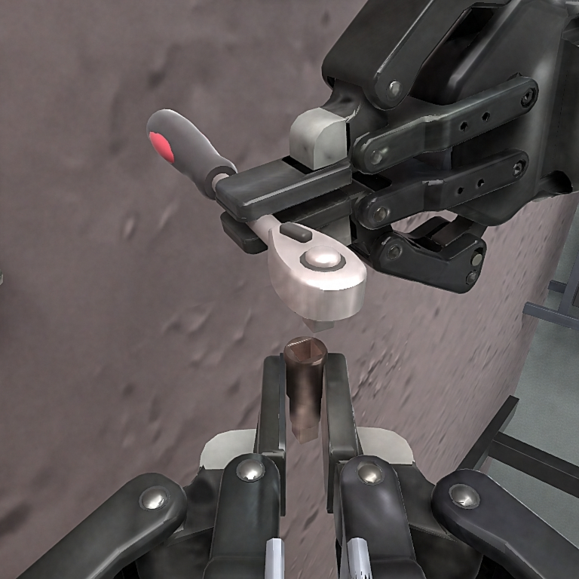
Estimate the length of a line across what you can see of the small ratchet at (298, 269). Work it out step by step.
Physical span ≈ 2.0 cm
Opposite edges: (276, 291), (331, 238)
Span in the image = √((331 - 276)² + (291 - 238)²) = 76 px
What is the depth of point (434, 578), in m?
0.107
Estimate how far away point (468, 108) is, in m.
0.161
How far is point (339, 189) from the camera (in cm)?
17.0
